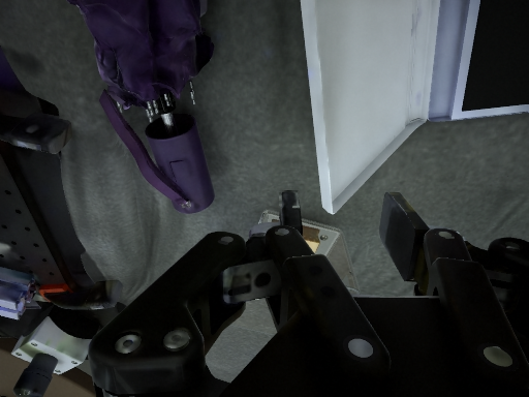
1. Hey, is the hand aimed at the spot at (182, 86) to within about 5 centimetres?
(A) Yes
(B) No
B
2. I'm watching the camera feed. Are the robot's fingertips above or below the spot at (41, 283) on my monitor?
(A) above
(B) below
A
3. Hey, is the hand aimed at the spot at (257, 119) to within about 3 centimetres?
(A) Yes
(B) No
B
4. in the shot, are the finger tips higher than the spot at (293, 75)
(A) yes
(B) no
B
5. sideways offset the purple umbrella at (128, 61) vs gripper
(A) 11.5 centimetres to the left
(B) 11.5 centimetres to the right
A
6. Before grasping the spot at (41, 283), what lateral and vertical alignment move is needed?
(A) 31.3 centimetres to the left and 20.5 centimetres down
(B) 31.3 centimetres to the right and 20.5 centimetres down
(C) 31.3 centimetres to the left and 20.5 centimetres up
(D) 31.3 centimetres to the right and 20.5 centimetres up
A
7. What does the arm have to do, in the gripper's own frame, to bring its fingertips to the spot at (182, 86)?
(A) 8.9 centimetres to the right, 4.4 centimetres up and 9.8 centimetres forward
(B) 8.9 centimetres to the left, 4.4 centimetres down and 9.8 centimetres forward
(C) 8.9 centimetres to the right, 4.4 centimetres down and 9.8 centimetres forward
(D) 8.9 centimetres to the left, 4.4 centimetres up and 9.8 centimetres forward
D
